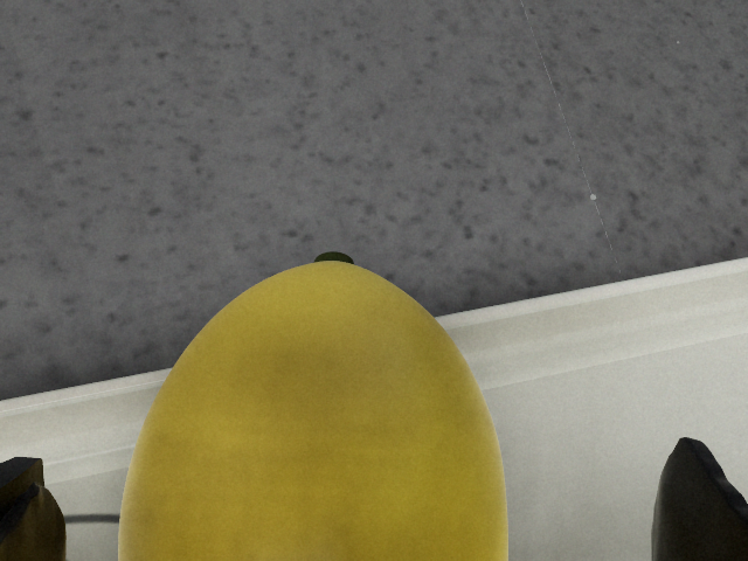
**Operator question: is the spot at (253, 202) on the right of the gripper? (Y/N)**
N

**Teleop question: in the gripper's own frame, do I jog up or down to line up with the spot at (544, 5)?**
up

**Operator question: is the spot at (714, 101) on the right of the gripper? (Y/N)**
Y

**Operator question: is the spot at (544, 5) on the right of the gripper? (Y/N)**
Y

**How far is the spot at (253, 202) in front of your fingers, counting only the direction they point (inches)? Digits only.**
3.8

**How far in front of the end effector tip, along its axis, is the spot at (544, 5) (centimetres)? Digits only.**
15.3

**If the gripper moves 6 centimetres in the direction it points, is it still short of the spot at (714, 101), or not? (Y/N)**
Y

